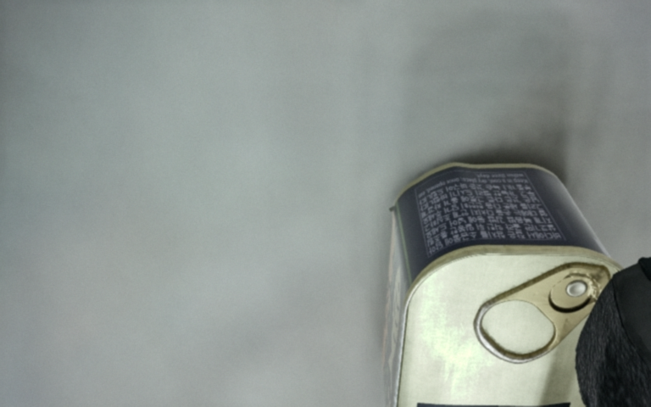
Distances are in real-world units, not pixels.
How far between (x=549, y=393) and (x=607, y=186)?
0.064 meters

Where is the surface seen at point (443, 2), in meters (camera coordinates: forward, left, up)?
(0.168, -0.030, 0.051)

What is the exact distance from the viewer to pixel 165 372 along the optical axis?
0.240 meters

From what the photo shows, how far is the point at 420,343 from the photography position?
0.168 meters

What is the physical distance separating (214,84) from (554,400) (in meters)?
0.126

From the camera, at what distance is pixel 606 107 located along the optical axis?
183 millimetres

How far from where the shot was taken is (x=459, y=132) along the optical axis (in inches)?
7.39

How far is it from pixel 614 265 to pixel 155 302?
0.471 feet

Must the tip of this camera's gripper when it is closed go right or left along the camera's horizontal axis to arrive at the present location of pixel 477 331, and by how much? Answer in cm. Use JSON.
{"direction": "right", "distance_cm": 4.8}

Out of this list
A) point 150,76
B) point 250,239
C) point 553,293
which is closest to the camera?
point 553,293

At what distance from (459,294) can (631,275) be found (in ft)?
0.233

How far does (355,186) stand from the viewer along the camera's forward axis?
0.648 feet

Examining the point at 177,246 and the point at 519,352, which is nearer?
the point at 519,352

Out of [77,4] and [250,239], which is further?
[250,239]

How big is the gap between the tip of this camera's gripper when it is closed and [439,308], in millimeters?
74

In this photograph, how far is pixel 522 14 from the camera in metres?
0.170

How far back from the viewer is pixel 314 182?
197 mm

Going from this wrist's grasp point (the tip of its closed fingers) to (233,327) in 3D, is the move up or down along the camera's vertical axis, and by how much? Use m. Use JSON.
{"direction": "down", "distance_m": 0.026}

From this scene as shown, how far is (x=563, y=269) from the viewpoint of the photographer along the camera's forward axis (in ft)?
0.504

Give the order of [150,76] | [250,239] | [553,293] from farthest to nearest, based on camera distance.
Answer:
[250,239] > [150,76] > [553,293]

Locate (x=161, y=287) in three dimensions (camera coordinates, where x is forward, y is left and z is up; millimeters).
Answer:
(218, 54, -28)

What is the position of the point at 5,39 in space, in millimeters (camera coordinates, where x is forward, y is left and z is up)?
(174, 84, 43)

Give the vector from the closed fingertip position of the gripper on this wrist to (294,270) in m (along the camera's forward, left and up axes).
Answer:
(0.116, -0.001, -0.005)

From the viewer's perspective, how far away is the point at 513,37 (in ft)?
0.568

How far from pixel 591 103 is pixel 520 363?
0.074m

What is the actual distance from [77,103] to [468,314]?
0.119m

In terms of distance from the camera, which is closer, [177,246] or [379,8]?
[379,8]
